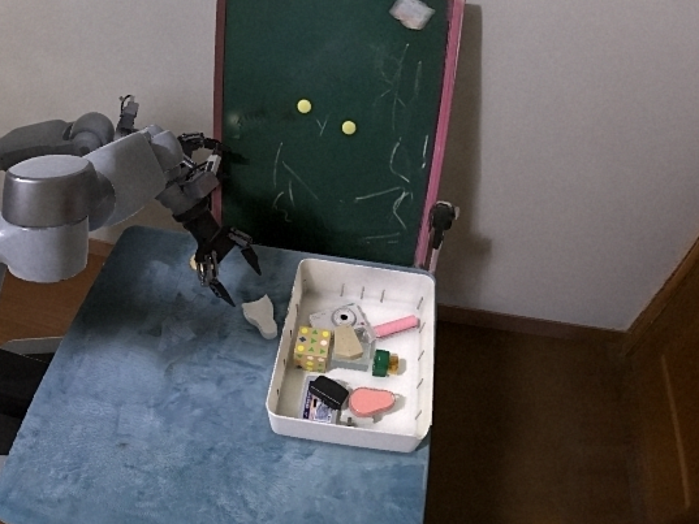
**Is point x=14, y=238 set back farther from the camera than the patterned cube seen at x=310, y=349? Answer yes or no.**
no

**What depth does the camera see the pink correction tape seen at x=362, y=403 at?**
31.8 inches

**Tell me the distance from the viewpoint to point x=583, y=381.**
67.6 inches

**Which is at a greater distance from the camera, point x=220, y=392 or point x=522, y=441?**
point x=522, y=441

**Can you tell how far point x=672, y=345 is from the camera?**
60.0 inches

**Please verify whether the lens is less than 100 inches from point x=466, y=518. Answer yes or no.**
yes

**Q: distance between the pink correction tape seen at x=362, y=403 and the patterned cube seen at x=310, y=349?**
5.0 inches

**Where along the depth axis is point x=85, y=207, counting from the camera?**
18.0 inches

